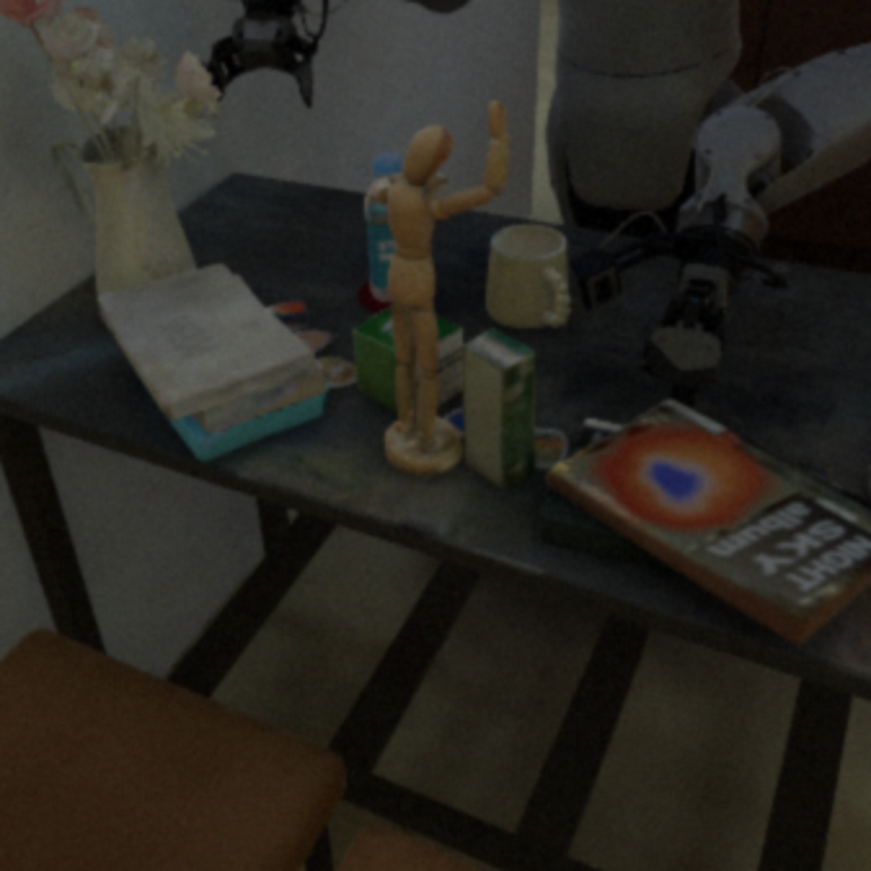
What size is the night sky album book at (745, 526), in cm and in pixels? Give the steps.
Physical span: about 23.5 cm
Opposite edges: (592, 444), (863, 589)
Span in pixels = sqrt((863 - 592)^2 + (589 - 444)^2) = 307 px
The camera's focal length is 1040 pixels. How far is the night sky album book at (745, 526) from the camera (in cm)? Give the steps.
Depth = focal length * physical span / span in pixels = 1040 * 23.5 / 307 = 79.6 cm
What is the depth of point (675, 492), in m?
0.850
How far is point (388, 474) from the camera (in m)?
0.976
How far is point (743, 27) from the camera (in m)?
2.392
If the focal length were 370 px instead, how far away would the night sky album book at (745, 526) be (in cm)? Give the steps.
Depth = focal length * physical span / span in pixels = 370 * 23.5 / 307 = 28.3 cm
